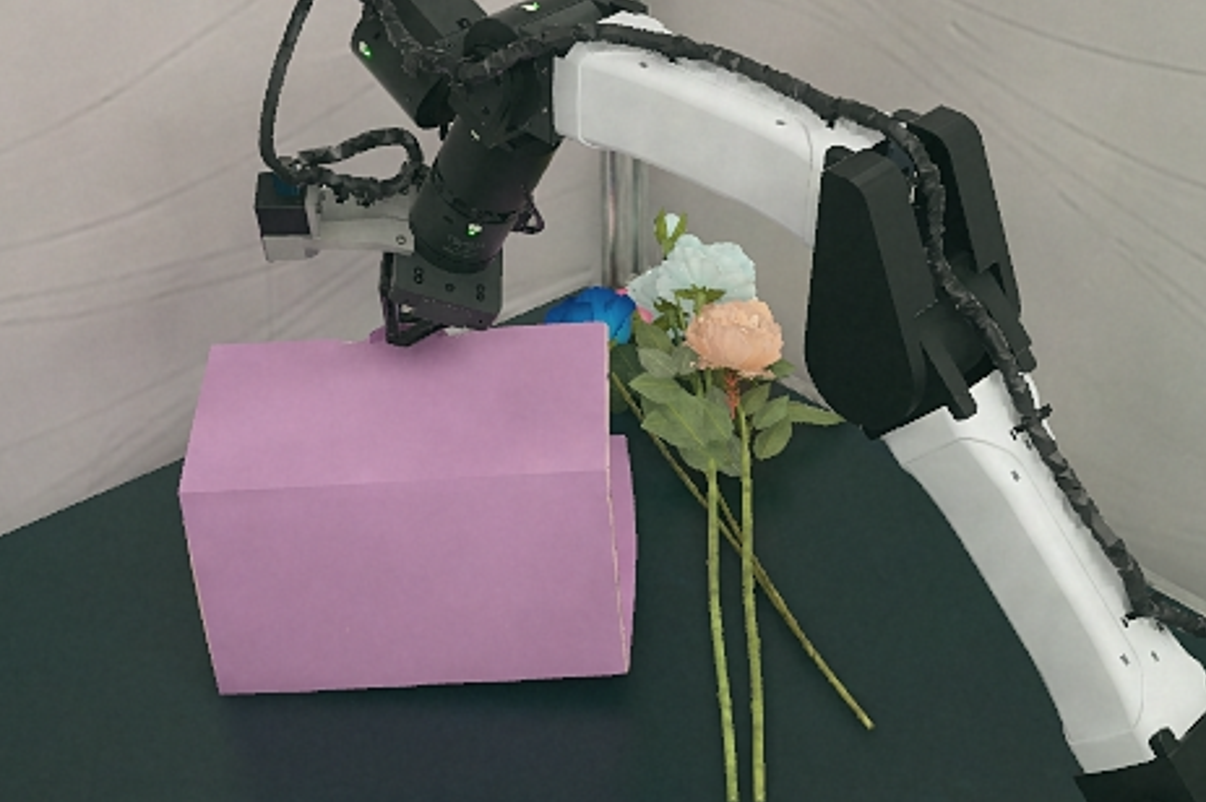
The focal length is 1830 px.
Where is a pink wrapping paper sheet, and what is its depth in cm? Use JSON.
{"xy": [412, 516], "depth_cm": 107.4}
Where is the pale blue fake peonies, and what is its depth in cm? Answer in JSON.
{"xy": [722, 277], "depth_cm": 137.2}
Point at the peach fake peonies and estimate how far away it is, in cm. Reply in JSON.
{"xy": [699, 428], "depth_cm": 130.4}
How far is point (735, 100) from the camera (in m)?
0.868
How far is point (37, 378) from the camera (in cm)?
125.6
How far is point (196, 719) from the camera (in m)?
1.113
